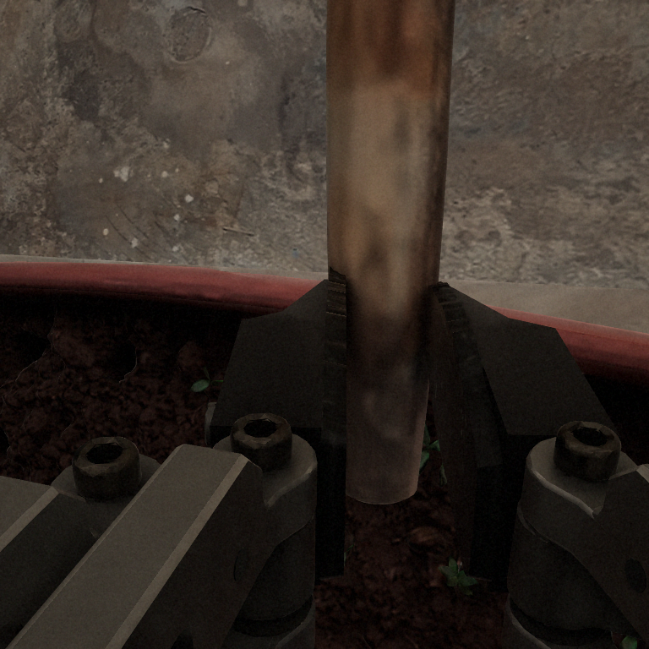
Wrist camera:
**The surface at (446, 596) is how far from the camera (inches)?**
12.3 inches

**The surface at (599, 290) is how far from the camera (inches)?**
16.0 inches

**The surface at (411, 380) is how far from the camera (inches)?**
5.0 inches

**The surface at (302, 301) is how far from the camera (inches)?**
4.4 inches

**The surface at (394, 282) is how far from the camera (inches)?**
4.8 inches

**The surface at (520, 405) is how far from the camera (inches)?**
3.2 inches

